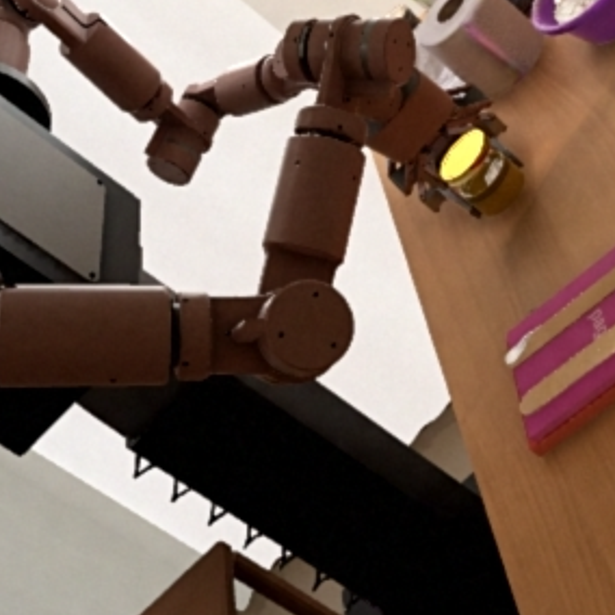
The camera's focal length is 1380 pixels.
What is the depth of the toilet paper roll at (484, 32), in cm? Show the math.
Physical size ≈ 10.4 cm
Edge pixels: (451, 71), (510, 4)
Size in pixels = √((510 - 451)² + (71 - 4)²) = 89 px
Depth = focal length · physical size / size in pixels = 1380 · 10.4 / 89 = 161.3 cm
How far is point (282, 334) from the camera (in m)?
0.97
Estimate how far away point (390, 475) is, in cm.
155.2
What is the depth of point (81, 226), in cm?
138.3
